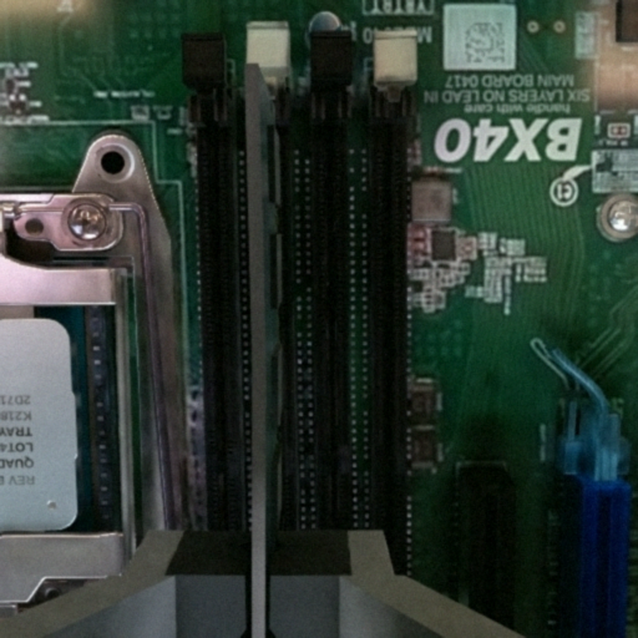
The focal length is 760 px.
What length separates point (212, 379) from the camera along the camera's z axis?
137mm

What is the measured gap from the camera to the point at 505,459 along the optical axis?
0.15 m

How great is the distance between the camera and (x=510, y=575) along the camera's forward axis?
0.449ft

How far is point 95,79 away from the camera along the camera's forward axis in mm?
137

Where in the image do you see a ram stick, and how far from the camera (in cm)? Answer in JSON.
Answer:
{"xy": [256, 127], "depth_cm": 8.2}

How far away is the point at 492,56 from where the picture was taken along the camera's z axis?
0.14 m

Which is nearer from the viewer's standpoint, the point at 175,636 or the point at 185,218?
the point at 175,636

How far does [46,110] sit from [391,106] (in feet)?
0.20

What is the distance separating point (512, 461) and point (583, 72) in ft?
0.24

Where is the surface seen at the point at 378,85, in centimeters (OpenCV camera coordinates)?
(0.9, -3.7, 12.2)

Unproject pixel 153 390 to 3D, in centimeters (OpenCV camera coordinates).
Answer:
(-3.0, 1.3, 13.8)

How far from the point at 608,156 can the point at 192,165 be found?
0.08m

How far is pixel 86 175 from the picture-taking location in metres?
0.14

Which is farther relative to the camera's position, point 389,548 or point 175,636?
point 389,548

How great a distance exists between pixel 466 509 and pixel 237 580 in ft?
0.20

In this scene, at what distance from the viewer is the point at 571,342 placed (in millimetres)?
143

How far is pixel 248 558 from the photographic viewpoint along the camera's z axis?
3.66 inches
